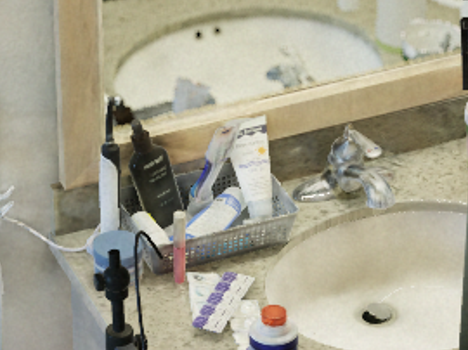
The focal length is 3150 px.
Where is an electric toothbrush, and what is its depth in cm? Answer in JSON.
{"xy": [106, 189], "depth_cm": 438.9}
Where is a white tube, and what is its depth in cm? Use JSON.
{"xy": [255, 132], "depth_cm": 450.3}
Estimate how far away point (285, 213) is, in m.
4.537
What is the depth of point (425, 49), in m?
4.594
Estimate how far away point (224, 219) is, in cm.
447.4
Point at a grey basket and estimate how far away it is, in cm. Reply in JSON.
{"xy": [243, 233], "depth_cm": 442.1}
